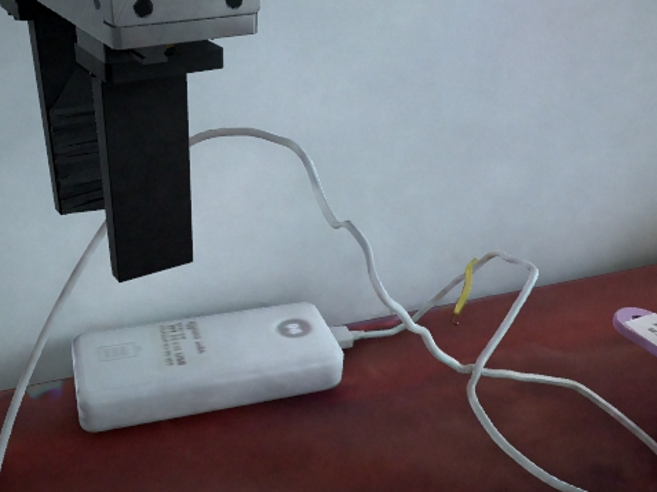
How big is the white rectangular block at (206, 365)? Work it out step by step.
Physical size ≈ 14.8 cm
Endpoints: (75, 384), (340, 346)
Size in the image = sqrt((340 - 75)^2 + (384 - 346)^2) = 268 px
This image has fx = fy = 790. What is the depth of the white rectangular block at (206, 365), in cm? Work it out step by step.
Depth = focal length * physical size / size in the image = 790 * 14.8 / 268 = 43.6 cm
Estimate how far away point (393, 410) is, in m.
0.464
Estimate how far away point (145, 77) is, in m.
0.233
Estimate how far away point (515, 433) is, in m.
0.453
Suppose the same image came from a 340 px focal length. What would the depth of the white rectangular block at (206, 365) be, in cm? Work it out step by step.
Depth = focal length * physical size / size in the image = 340 * 14.8 / 268 = 18.8 cm
